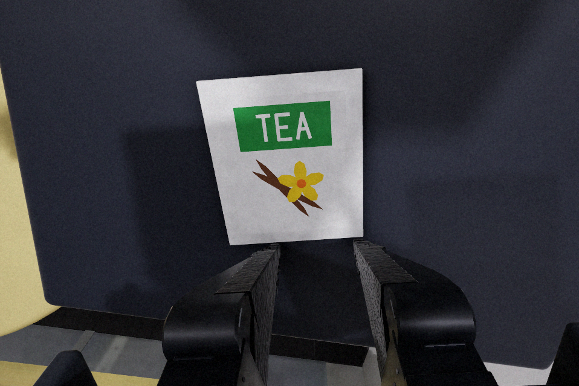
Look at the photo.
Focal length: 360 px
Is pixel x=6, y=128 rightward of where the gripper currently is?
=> Nope
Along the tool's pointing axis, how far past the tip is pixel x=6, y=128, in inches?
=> Approximately 10.0 inches
